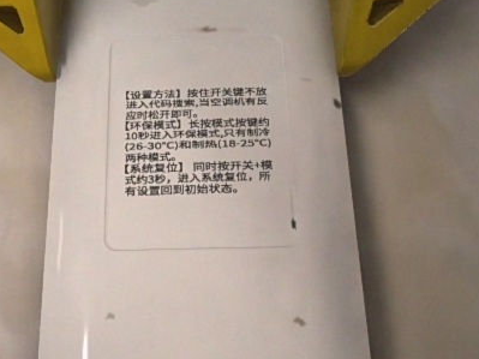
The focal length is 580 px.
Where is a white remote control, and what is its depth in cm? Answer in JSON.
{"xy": [251, 286], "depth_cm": 9.2}
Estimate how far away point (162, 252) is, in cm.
9.4
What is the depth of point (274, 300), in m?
0.091
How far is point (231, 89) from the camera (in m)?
0.104
